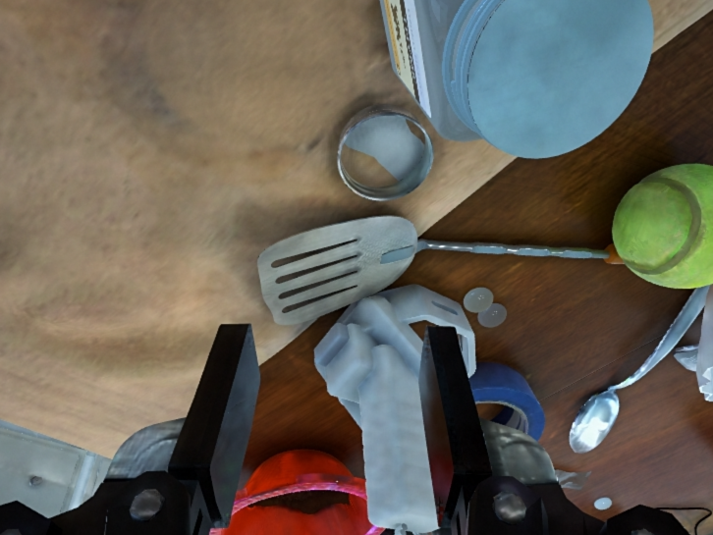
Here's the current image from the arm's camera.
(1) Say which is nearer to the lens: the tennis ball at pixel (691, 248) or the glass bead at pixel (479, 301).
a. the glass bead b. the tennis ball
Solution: b. the tennis ball
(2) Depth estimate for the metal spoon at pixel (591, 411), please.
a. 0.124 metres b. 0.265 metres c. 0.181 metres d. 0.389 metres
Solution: d. 0.389 metres
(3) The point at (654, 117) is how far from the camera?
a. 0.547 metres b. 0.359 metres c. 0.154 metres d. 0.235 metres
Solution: d. 0.235 metres
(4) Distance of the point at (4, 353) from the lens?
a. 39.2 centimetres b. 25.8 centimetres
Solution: b. 25.8 centimetres
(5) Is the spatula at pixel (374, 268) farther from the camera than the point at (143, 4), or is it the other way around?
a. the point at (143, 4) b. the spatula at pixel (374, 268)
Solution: b. the spatula at pixel (374, 268)
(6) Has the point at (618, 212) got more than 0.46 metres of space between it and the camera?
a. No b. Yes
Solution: a. No
